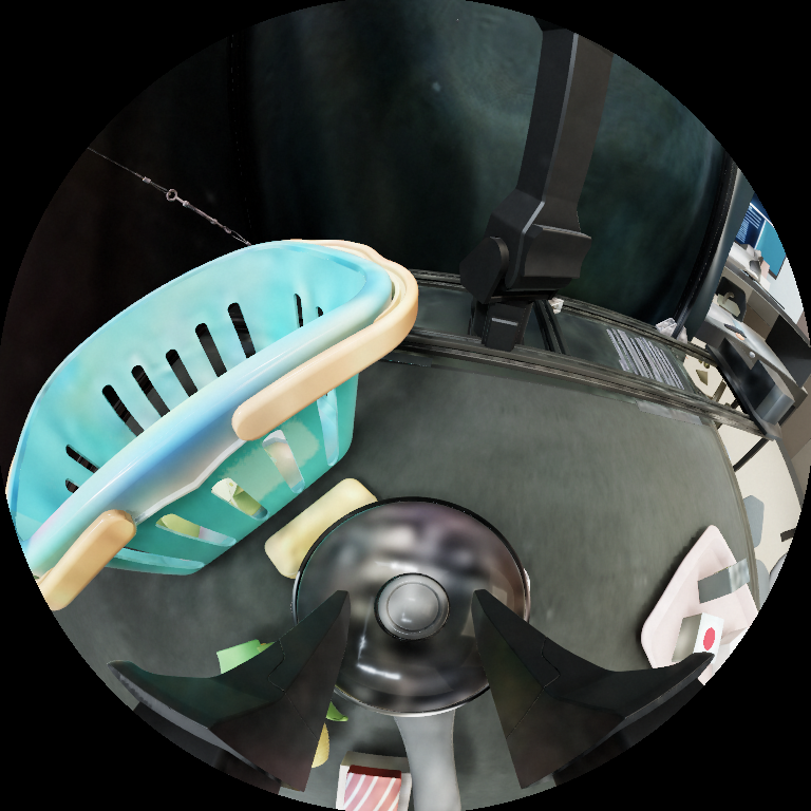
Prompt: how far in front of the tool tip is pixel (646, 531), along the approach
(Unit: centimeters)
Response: 6.4 cm

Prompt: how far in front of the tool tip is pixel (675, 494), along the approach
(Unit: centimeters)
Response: 8.2 cm

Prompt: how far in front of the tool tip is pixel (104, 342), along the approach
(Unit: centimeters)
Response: 4.3 cm

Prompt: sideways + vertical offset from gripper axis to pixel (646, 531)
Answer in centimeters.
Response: right by 19.0 cm / down by 3.5 cm

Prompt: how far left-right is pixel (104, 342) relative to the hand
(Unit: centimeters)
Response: left by 22.4 cm

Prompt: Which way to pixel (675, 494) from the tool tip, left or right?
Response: right

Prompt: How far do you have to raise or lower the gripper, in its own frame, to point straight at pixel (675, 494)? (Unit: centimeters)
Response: down by 1.8 cm

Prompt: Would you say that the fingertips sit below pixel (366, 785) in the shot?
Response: no

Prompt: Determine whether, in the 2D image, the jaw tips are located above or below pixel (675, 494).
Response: below

